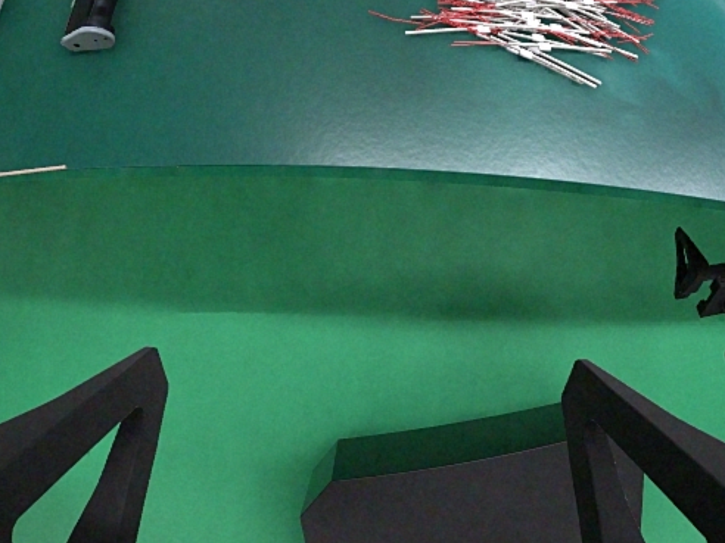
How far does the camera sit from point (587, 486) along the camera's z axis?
3.60 inches

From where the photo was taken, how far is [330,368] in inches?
37.70

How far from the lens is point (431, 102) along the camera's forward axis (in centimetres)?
22.4

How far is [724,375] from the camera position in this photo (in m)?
0.954

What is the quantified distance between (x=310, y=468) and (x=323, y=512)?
25.8cm

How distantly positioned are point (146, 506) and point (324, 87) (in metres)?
1.087

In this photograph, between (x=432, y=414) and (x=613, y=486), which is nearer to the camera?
(x=613, y=486)

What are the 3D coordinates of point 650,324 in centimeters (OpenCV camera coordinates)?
(66.1, 12.2, 95.8)

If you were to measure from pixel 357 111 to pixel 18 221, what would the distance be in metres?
1.128

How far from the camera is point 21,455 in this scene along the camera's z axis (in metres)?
0.055

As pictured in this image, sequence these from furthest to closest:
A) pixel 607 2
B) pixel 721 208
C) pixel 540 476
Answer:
1. pixel 540 476
2. pixel 721 208
3. pixel 607 2

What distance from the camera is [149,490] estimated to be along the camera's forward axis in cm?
95.1

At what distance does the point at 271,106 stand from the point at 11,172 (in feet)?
0.528

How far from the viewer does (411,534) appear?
0.700m

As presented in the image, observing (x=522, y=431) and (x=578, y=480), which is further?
(x=522, y=431)

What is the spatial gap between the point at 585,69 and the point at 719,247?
106.8 centimetres

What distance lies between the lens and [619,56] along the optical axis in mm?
224

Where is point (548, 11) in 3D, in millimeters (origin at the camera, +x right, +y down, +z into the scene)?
(102, -142, 221)

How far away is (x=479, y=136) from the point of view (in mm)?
223

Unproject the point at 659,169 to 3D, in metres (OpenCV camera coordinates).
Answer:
(0.162, -0.055, 0.223)

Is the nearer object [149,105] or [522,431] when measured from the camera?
[149,105]

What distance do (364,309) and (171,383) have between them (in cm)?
44.7

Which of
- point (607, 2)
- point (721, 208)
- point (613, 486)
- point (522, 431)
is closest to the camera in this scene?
point (613, 486)
